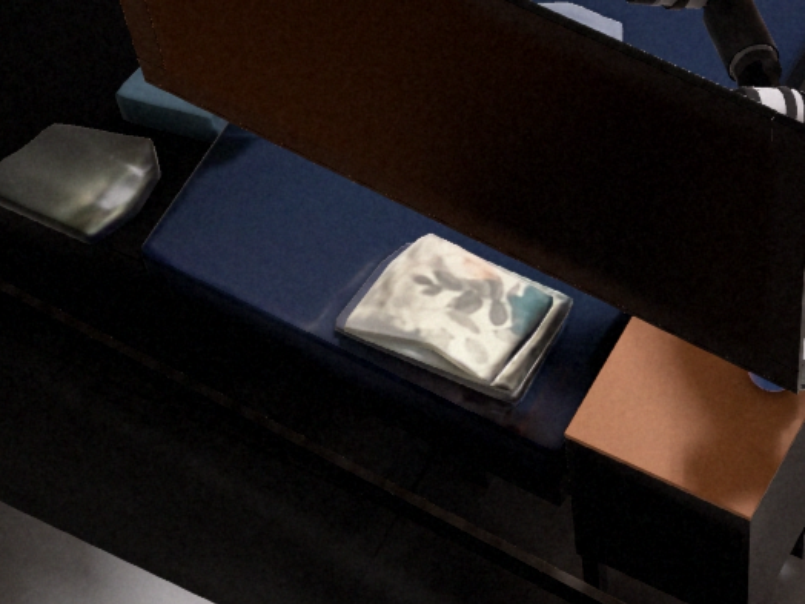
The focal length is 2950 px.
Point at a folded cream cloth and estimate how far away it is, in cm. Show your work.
Pixel: (463, 326)
Endpoints: (381, 278), (519, 350)
Apparent size = sqrt((519 - 381)**2 + (350 - 278)**2) = 156 px
Actual size ~ 24.2 cm
Depth = focal length * actual size / apparent size = 2950 * 24.2 / 156 = 457.6 cm
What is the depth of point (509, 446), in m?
4.441
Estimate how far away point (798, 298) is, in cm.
342.9
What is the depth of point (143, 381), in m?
4.996
